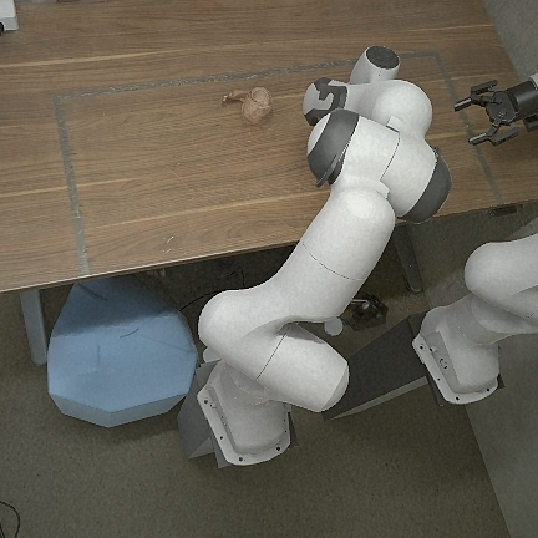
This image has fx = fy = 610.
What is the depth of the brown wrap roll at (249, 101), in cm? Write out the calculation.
Real span ~ 10.2 cm
Opposite edges: (234, 89), (267, 115)
Span in pixels = sqrt((267 - 234)**2 + (115 - 89)**2) = 42 px
Distance from the camera = focal length * real span / span in pixels = 610 * 10.2 / 42 = 148.1 cm
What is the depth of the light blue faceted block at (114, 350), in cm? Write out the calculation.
Real span ~ 39.4 cm
Opposite edges: (47, 363), (191, 337)
Span in pixels = sqrt((191 - 47)**2 + (363 - 337)**2) = 146 px
Distance from the camera = focal length * real span / span in pixels = 610 * 39.4 / 146 = 164.6 cm
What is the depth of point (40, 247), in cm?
131.0
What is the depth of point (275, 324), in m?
0.890
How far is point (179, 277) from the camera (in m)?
2.261
